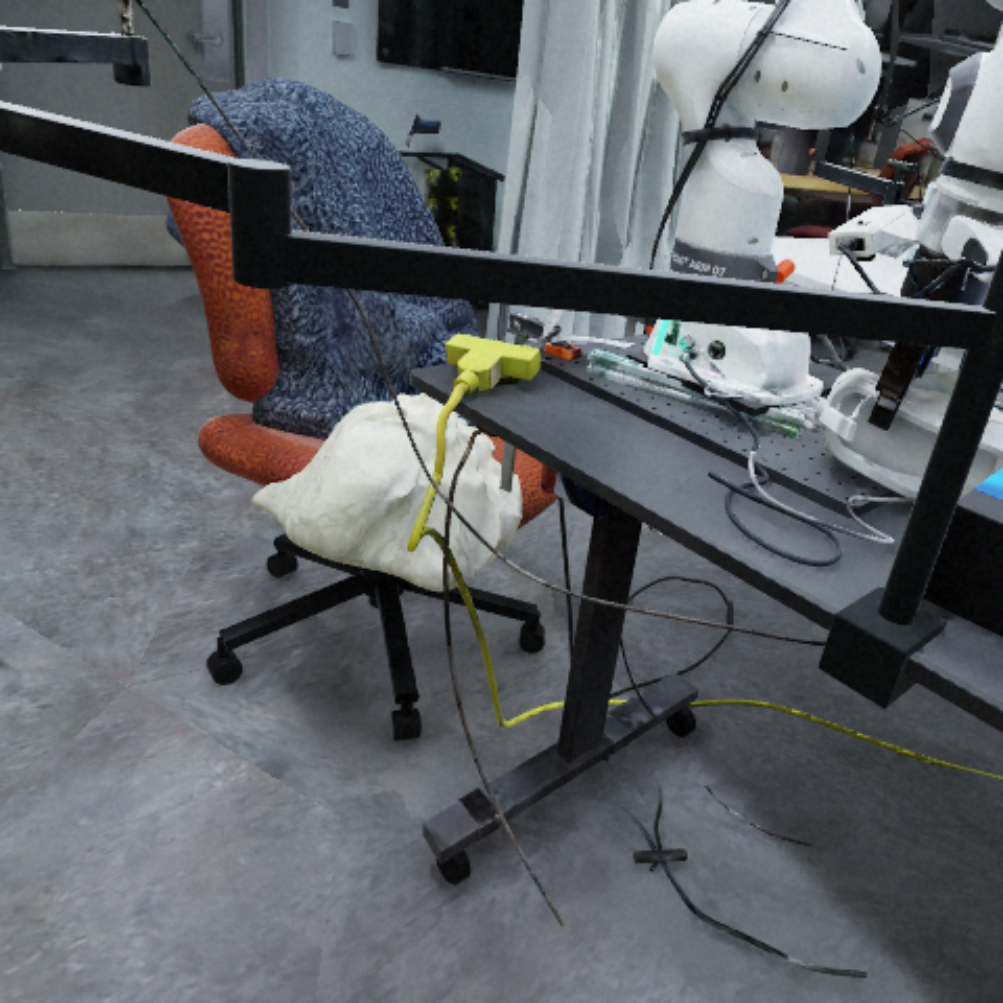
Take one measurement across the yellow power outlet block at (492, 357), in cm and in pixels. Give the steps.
True span ≈ 8.9 cm
Endpoints: (457, 366), (530, 348)
Span in the image = √((530 - 457)² + (366 - 348)²) = 75 px
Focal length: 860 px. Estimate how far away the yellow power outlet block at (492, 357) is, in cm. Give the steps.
Depth = focal length × true span / span in the image = 860 × 8.9 / 75 = 102.1 cm
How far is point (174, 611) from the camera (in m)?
1.748
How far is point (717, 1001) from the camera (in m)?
1.179
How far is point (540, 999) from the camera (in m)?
1.144
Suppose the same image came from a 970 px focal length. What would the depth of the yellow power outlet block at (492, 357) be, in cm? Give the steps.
Depth = focal length × true span / span in the image = 970 × 8.9 / 75 = 115.1 cm
